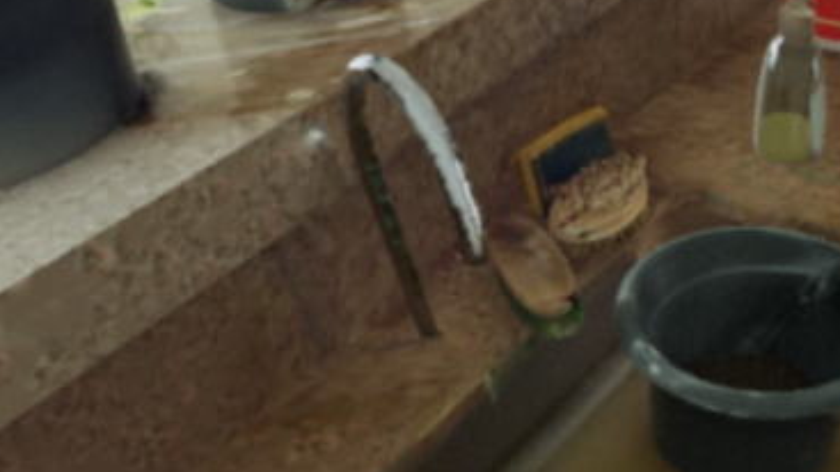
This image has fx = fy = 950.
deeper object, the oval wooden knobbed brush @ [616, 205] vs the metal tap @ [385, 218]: The oval wooden knobbed brush
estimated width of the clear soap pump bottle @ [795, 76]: 5.7 cm
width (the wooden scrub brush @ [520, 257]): 5.9 cm
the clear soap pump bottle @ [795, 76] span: 10.0 cm
